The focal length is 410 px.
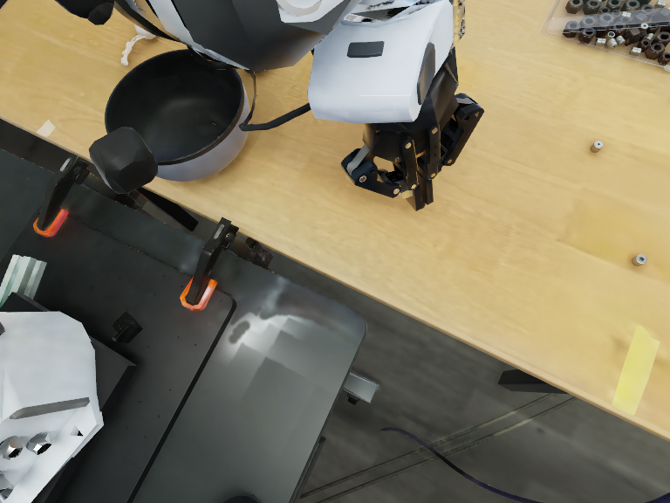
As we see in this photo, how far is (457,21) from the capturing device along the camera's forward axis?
24.5 cm

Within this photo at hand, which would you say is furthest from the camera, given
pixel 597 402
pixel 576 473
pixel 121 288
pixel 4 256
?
pixel 576 473

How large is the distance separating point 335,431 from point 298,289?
808 millimetres

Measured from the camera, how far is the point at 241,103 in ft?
1.609

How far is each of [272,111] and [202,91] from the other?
0.103 meters

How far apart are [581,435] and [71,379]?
3.762 feet

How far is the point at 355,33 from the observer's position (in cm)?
23.4

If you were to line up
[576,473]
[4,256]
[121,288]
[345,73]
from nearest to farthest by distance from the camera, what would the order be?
1. [345,73]
2. [121,288]
3. [4,256]
4. [576,473]

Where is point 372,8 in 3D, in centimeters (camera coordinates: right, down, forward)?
(2.0, -13.2, 22.5)

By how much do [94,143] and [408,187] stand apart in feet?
1.024

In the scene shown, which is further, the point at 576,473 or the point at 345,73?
the point at 576,473

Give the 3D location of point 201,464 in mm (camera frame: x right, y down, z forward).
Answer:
(-135, 215, 418)

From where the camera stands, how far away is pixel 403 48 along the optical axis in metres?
0.222

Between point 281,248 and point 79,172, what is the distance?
0.867ft

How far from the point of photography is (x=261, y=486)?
1.326 ft

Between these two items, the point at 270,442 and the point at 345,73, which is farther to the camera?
the point at 270,442

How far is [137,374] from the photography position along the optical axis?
1.450 ft

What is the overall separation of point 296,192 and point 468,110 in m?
0.252

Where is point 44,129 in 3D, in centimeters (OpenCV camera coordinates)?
(-44.0, -18.4, 62.6)

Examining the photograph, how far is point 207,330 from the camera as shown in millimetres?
446

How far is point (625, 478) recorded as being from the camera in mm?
1007

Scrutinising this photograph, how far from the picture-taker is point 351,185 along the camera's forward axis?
527 millimetres

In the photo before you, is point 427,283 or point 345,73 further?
point 427,283
